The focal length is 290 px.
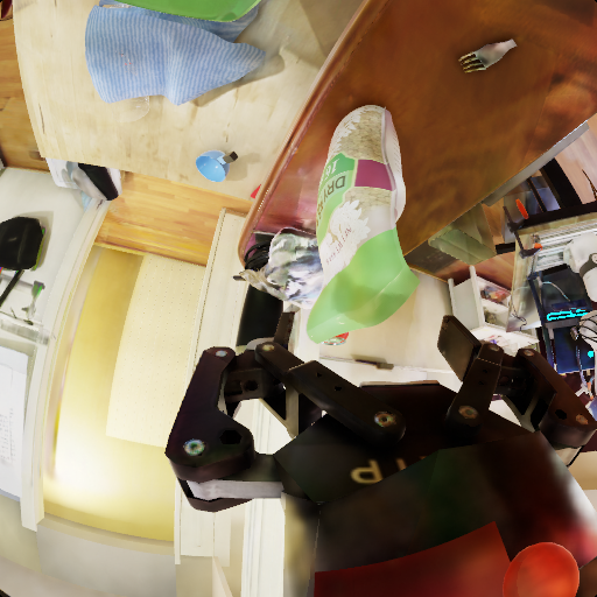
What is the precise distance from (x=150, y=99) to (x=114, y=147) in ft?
0.50

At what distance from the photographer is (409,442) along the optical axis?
0.225 ft

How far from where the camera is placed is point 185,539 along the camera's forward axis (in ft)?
3.59

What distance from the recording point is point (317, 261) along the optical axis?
429mm

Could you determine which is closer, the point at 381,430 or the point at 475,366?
the point at 381,430

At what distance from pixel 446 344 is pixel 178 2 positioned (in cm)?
27.8

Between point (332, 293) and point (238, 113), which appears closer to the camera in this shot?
point (332, 293)

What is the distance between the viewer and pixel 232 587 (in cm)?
105.4

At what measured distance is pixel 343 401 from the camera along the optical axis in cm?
7.8

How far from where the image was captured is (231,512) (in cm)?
126.6

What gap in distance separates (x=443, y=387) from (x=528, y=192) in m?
1.75

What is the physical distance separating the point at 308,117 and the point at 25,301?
6.138 ft

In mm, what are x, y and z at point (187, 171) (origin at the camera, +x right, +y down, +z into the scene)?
(-228, -259, 525)

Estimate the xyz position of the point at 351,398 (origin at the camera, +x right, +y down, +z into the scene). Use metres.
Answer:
(0.015, 0.029, 0.079)

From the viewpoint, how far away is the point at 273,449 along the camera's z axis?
2.071 feet

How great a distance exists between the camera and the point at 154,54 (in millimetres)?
253

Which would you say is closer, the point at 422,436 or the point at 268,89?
the point at 422,436

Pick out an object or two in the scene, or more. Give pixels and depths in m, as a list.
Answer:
- blue container (217, 170): 0.507 m
- food pouch (363, 239): 0.168 m
